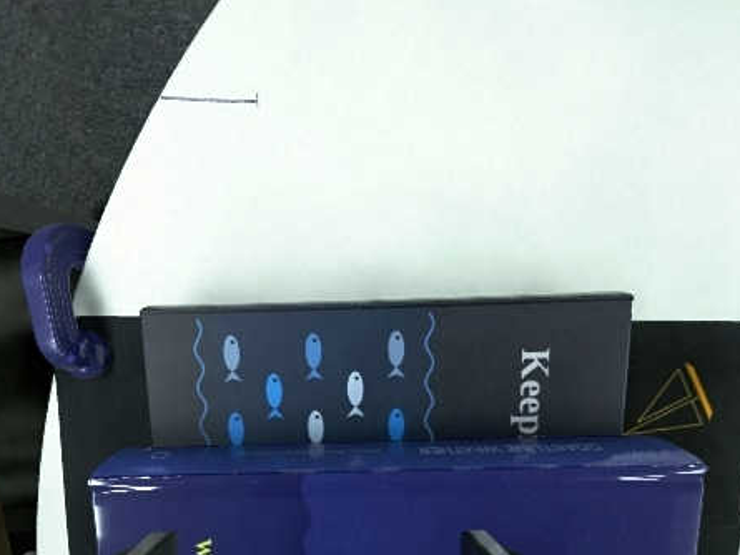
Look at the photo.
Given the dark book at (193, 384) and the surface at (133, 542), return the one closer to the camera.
the surface at (133, 542)
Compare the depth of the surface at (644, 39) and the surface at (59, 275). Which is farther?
the surface at (644, 39)
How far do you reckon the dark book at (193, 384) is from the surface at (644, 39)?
about 30.3 cm
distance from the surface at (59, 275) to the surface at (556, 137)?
about 29.3 cm
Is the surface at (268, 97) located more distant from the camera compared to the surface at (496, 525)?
yes
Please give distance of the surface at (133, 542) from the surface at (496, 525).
about 15.6 cm
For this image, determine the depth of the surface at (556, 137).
about 26.7 cm
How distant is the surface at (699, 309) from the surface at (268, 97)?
about 28.0 cm
